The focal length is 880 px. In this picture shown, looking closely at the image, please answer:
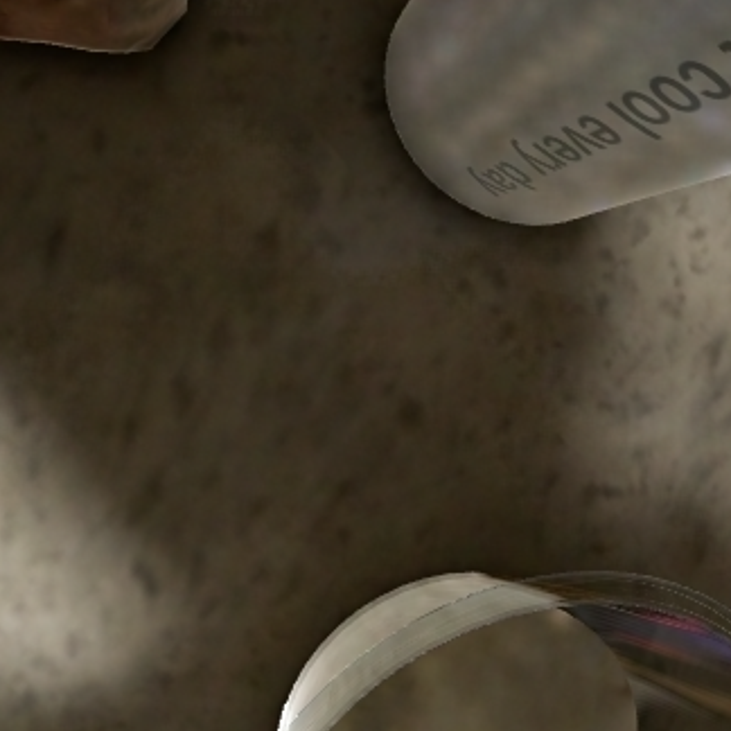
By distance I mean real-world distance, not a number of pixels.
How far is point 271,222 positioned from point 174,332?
0.116 feet

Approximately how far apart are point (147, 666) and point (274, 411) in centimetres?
7.2

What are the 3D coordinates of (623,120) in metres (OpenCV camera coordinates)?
(0.040, -0.039, 0.129)

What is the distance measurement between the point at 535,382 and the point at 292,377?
0.205ft

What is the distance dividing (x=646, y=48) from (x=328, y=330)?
119mm

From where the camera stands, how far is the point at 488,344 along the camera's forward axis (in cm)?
22.0

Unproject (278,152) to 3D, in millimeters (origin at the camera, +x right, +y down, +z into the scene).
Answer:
(-20, -52, 209)

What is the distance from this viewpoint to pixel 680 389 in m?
0.231

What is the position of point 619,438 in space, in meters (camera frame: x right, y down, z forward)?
(0.068, 0.018, 0.228)

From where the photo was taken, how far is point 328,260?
0.696 ft

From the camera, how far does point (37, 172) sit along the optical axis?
198 mm

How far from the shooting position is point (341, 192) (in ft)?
0.697

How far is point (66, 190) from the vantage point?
7.87 inches

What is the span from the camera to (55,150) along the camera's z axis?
0.653 feet

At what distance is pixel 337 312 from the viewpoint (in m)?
0.213

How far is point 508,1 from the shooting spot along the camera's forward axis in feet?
0.429
